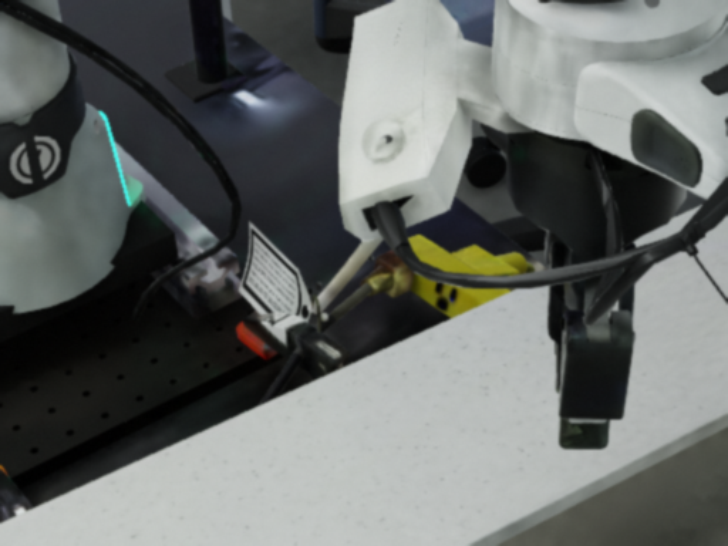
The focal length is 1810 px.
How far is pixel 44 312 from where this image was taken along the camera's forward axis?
120.7 centimetres

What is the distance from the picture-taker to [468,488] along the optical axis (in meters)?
0.945

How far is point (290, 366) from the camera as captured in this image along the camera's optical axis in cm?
116.5

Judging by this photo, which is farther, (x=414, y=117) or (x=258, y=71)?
(x=258, y=71)

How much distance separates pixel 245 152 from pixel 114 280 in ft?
0.770

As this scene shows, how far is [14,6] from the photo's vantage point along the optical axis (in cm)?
106.8

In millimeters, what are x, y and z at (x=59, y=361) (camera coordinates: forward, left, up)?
(1233, 208, -61)

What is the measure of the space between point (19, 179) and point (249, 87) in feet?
1.283

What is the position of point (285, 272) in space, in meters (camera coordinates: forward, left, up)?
(1.197, 0.052, 0.000)

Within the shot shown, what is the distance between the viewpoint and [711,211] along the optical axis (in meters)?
0.600

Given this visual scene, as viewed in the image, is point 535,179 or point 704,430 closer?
point 535,179

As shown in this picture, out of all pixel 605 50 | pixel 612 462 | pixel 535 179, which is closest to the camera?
pixel 605 50

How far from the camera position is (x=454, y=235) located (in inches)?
52.42

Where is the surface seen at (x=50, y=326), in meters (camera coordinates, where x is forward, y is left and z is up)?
(1.262, 0.219, -0.037)

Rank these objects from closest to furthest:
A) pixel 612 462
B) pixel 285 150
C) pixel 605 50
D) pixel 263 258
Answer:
1. pixel 605 50
2. pixel 612 462
3. pixel 263 258
4. pixel 285 150

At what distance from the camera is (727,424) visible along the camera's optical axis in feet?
3.216

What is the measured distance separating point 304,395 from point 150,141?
0.494 metres

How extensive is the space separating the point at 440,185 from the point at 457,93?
2.04 inches

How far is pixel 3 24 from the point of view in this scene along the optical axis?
1.078m

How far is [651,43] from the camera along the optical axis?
0.649 meters

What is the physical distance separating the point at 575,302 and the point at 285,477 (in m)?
0.271

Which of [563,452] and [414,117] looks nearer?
[414,117]

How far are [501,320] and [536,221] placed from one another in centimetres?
32.4
